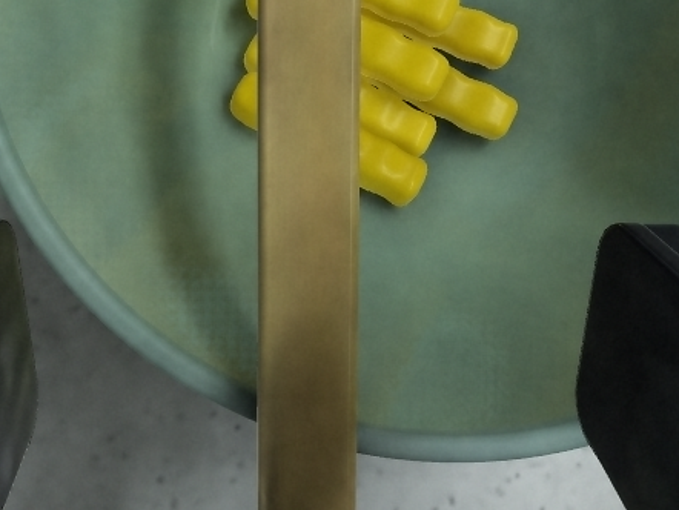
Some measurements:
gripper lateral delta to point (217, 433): left by 1.9 cm
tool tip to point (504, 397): 7.2 cm
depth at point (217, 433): 20.2 cm
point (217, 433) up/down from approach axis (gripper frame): down by 10.1 cm
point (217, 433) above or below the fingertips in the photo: below
